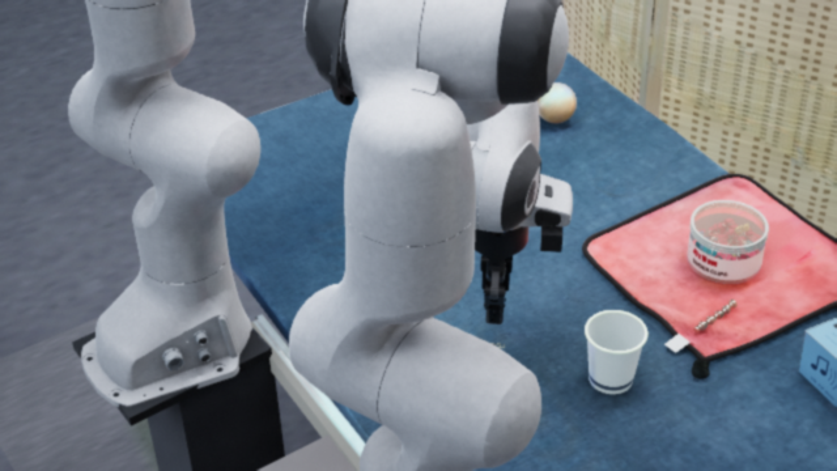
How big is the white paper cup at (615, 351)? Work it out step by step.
Actual size: about 10.5 cm
Endpoints: (615, 310), (615, 393)
Apparent size = 393 - 310 = 83 px
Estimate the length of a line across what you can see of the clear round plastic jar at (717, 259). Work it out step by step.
Actual size: about 10.1 cm
Endpoints: (686, 255), (760, 266)
Apparent size = sqrt((760 - 686)^2 + (266 - 255)^2) = 75 px
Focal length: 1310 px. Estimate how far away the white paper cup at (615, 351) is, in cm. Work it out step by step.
Depth = focal length * actual size / apparent size = 1310 * 10.5 / 83 = 165.7 cm
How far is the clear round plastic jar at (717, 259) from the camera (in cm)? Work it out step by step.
Depth = focal length * actual size / apparent size = 1310 * 10.1 / 75 = 176.4 cm
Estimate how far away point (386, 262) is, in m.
1.066
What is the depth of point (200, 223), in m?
1.556
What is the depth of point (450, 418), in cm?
113.7
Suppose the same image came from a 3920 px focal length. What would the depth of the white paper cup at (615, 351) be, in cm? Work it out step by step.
Depth = focal length * actual size / apparent size = 3920 * 10.5 / 83 = 495.9 cm
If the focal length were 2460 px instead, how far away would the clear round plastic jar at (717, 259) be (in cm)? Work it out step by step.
Depth = focal length * actual size / apparent size = 2460 * 10.1 / 75 = 331.3 cm
